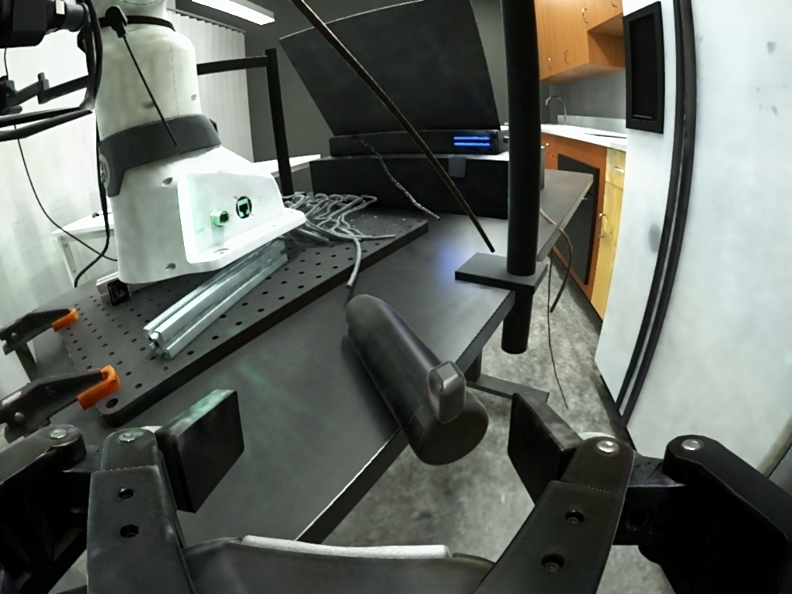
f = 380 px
Verify: TCP axis passes within 2.2 cm of the black cylinder at pixel (395, 363). Yes or no? yes
I need to know which of the point at (89, 368) and the point at (363, 468) is closer to the gripper fingertips. point at (363, 468)
where's the point at (332, 283) from the tool tip, lateral vertical and depth
Answer in centimeters. Number only. Positive means left and down and forward. 5.6, -2.6, 25.8
How much farther forward along the approach axis is the black cylinder at pixel (395, 363) than the fingertips (centimeters)? Number only. 8.1
